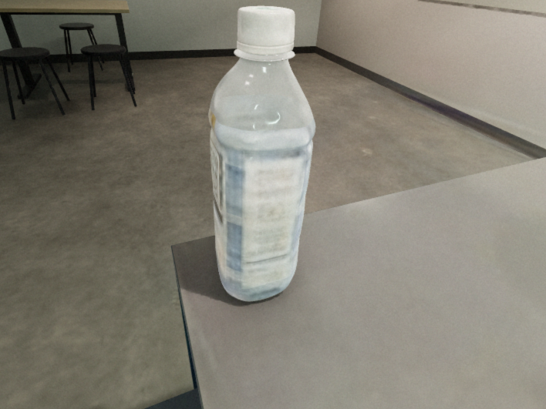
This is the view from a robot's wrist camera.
How far from the camera would you say the spot at (125, 266) is (centimetres)? Tell me briefly.
The camera depth at the spot at (125, 266) is 134.1 centimetres.
How far from the camera would you say the plastic bottle at (258, 257) is (centimetres)? Use a full sentence.
The camera depth at the plastic bottle at (258, 257) is 21.9 centimetres.
How far from the camera would you say the spot at (230, 292) is (centimetres)? Tell me briefly.
The camera depth at the spot at (230, 292) is 24.4 centimetres.
How far from the camera would you say the spot at (109, 310) is (centimetres)? Tell me briefly.
The camera depth at the spot at (109, 310) is 118.7 centimetres.
How far from the camera would you say the spot at (153, 208) is (centimetres)? Tell me briefly.
The camera depth at the spot at (153, 208) is 163.8 centimetres.
How far from the camera would you say the spot at (254, 226) is (centimetres)? Tell me briefly.
The camera depth at the spot at (254, 226) is 19.9 centimetres.
What distance separates the spot at (207, 161) from the camera (centimetres)? Use a full sentence.
Looking through the camera, the spot at (207, 161) is about 203.1 centimetres away.
What's the z-distance of the spot at (128, 334) from the camera (centimetres)? Tell me briefly.
The depth of the spot at (128, 334) is 112.5 centimetres.
